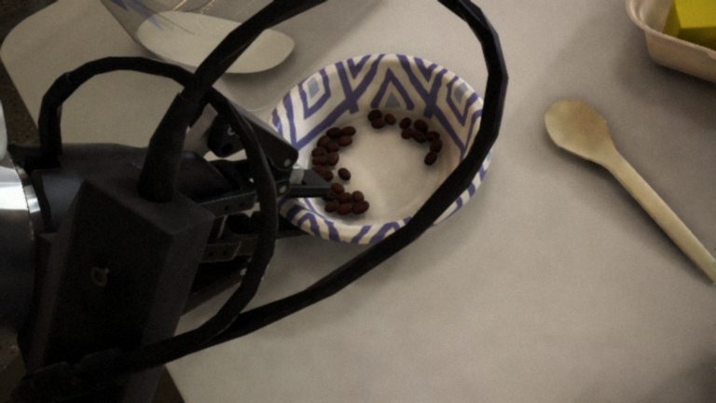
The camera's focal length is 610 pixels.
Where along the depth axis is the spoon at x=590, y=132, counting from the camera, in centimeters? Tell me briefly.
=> Its depth is about 40.0 cm.
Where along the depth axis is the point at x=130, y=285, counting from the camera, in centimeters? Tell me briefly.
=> Its depth is about 18.3 cm.
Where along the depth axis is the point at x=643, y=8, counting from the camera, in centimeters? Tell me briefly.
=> Its depth is about 40.6 cm.
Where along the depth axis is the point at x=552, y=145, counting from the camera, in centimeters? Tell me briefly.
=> Its depth is about 40.3 cm.
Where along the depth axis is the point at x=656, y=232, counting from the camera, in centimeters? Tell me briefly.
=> Its depth is about 35.7 cm.
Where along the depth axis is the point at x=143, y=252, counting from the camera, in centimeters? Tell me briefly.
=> Its depth is about 17.7 cm.
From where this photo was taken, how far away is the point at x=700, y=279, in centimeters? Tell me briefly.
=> 33.8 cm, roughly.
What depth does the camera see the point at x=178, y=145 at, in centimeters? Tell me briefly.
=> The camera is 17.7 cm from the point at x=178, y=145.
